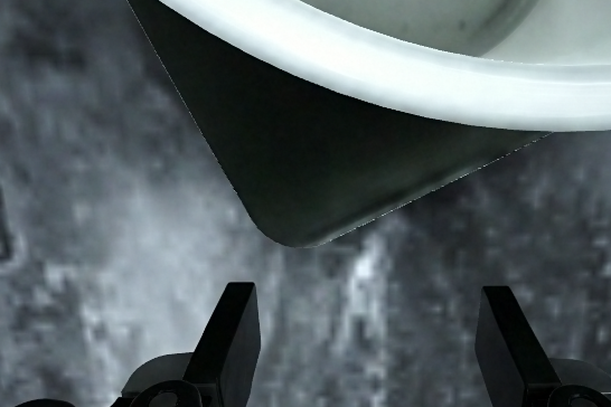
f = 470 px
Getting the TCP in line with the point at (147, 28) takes 0.055 metres left and 0.074 metres up.
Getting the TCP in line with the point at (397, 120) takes 0.007 metres right and 0.051 metres up.
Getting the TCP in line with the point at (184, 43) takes 0.046 metres left and 0.070 metres up.
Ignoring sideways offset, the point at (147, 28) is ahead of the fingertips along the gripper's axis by 0.010 metres.
